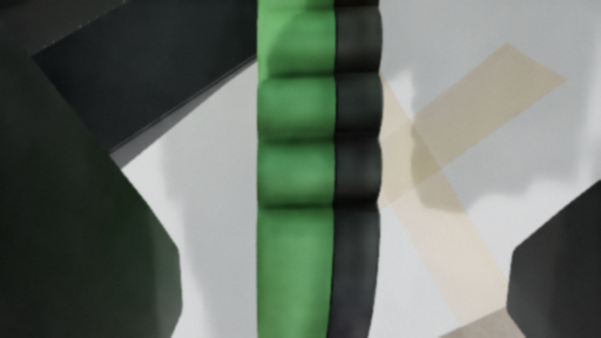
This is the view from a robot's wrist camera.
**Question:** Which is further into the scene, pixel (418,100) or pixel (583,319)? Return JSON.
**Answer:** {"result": "pixel (418,100)"}

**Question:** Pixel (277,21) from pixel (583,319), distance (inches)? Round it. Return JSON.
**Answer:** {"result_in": 2}

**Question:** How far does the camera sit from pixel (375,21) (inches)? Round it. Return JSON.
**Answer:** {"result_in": 3}

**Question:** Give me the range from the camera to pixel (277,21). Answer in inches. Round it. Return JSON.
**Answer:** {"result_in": 3}

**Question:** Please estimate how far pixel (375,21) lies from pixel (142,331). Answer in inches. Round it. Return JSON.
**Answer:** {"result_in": 2}

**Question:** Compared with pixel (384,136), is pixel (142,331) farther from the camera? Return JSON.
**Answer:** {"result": false}

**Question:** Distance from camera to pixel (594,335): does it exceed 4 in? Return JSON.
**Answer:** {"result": false}

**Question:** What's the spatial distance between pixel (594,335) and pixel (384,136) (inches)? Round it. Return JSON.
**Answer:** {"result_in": 6}

